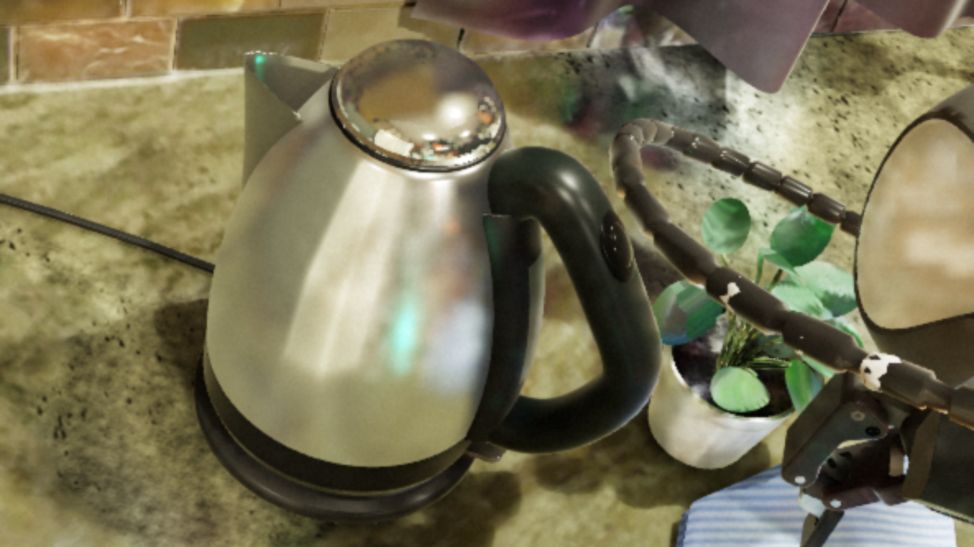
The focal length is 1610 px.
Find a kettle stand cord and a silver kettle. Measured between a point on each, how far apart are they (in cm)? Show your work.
Kettle stand cord: at (101, 227), depth ≈ 93.3 cm
Silver kettle: at (327, 278), depth ≈ 72.4 cm
Difference across the image ≈ 13.8 cm
Depth difference = 93.3 - 72.4 = 20.9 cm
Straight-line distance = sqrt(difference across the image^2 + depth difference^2) = sqrt(13.8^2 + 20.9^2) = 25.0 cm
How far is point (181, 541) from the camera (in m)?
0.810
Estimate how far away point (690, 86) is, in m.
1.120
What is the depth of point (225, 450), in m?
0.838
